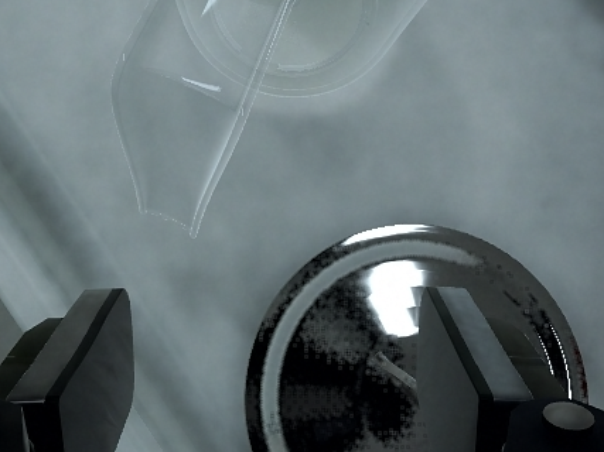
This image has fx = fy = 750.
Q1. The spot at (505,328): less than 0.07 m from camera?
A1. no

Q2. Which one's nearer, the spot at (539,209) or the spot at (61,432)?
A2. the spot at (61,432)

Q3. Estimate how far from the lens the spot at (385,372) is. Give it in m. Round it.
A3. 0.22 m

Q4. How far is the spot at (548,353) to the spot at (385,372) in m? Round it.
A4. 0.05 m

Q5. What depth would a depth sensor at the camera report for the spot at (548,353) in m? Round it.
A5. 0.22 m

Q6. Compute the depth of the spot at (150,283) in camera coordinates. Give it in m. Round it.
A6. 0.22 m

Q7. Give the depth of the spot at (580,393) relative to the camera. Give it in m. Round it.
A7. 0.22 m

